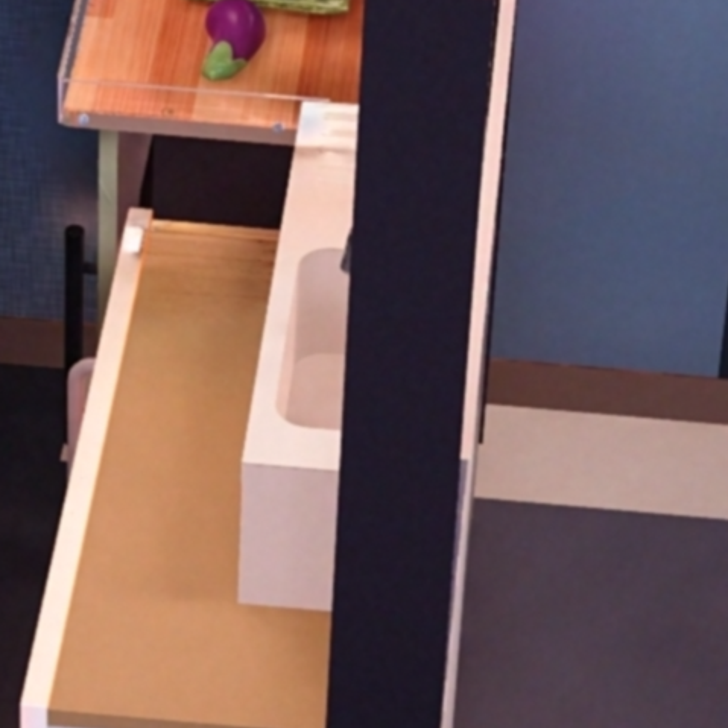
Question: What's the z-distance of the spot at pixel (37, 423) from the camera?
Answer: About 3.15 meters.

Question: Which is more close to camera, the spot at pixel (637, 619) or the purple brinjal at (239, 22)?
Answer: The purple brinjal at (239, 22).

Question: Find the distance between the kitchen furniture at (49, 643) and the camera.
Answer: About 2.28 meters.

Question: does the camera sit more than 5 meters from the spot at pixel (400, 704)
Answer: No.

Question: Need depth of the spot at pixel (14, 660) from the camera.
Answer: About 2.94 meters.

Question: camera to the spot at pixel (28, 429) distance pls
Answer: About 3.14 meters.

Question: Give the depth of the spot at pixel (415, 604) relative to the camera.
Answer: About 2.16 meters.

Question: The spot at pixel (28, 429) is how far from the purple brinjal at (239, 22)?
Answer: About 0.62 meters.

